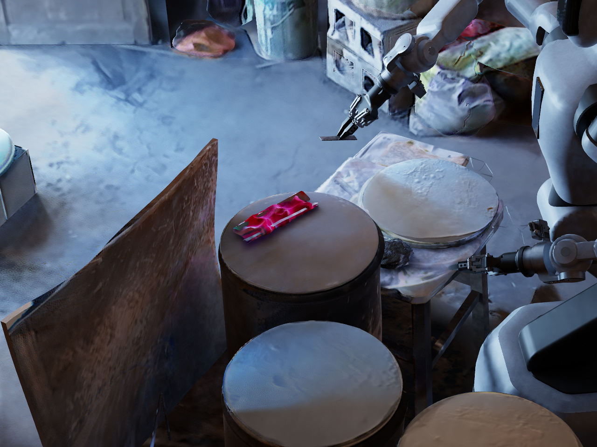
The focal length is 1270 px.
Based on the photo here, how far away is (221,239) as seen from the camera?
3089 millimetres

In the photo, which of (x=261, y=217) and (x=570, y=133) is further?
(x=261, y=217)

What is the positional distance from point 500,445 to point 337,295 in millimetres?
582

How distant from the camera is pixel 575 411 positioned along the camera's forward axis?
3.374m

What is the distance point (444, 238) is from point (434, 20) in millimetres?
607

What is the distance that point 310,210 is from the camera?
3.155 m

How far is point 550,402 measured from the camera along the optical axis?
11.150 feet

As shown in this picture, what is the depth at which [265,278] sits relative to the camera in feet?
9.740

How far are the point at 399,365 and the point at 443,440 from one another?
9.88 inches

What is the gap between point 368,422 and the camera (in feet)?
8.568

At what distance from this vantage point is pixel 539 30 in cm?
313.2

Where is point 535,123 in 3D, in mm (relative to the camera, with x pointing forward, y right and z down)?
(3019, 563, -239)

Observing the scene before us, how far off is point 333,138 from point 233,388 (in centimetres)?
84.6

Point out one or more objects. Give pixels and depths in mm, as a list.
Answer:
- large round disc (456, 209): 3536 mm

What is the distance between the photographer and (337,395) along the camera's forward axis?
2.668m

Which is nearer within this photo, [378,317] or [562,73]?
[562,73]

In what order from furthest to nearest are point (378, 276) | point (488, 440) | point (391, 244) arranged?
1. point (391, 244)
2. point (378, 276)
3. point (488, 440)

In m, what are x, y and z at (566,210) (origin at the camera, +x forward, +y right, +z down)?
(3.117, 0.659, -0.031)
